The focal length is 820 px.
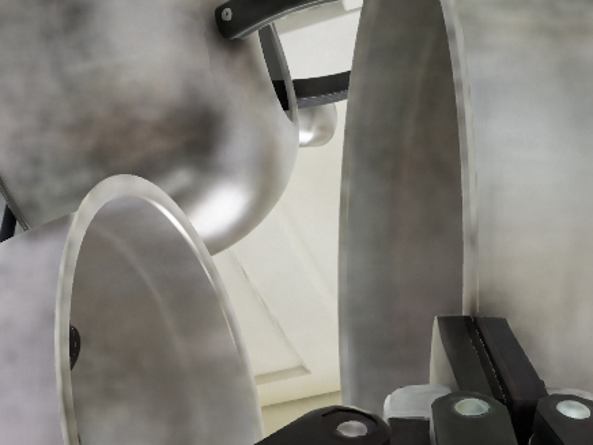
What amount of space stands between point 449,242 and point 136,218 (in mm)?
138

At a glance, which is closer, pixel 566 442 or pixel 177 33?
pixel 566 442

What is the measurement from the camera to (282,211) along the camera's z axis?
119.5 centimetres

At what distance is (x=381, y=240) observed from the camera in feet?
1.21

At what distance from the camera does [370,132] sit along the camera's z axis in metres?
0.35

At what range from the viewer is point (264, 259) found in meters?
1.27

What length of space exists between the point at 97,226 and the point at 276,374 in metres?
1.26

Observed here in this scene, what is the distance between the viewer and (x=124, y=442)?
37.7 cm

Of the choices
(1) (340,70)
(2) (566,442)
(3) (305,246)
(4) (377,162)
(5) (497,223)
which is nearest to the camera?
(2) (566,442)

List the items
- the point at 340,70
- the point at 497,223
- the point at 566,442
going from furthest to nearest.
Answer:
the point at 340,70, the point at 497,223, the point at 566,442

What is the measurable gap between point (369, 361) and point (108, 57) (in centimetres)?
17.6

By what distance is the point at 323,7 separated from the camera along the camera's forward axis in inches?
31.27

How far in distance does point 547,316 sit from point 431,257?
0.20 m

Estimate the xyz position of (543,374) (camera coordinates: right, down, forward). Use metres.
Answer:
(0.052, 0.032, 0.172)

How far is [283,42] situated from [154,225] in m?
0.49

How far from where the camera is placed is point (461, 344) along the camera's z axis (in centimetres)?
15.0

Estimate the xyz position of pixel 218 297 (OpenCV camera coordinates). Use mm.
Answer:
(-35, 34, 372)

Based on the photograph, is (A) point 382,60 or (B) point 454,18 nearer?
(B) point 454,18

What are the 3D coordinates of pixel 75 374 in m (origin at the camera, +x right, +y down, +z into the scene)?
(-0.100, 0.069, 0.373)

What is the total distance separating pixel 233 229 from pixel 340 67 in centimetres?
43.3

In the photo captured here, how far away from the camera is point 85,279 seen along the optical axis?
0.36m

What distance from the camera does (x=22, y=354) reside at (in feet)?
0.76

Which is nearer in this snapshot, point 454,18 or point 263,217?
point 454,18
